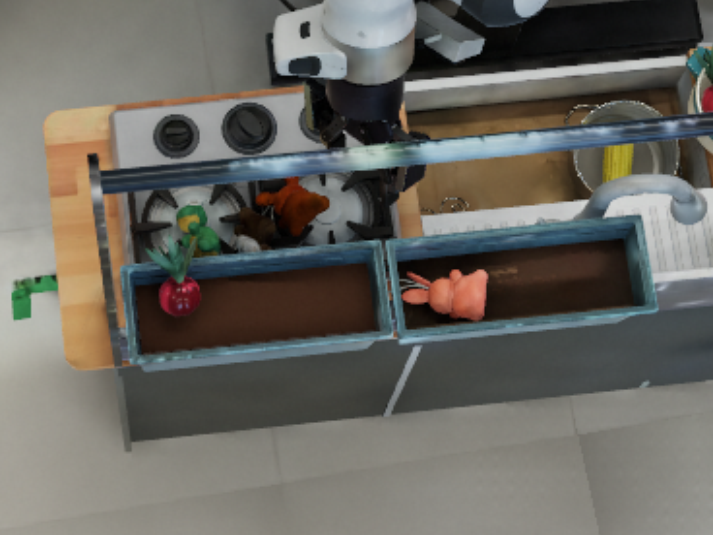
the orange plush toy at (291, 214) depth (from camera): 2.25 m.
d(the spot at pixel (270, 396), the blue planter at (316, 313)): 0.46 m.
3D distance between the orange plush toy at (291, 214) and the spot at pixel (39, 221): 0.74 m.
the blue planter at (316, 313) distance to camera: 2.16 m.
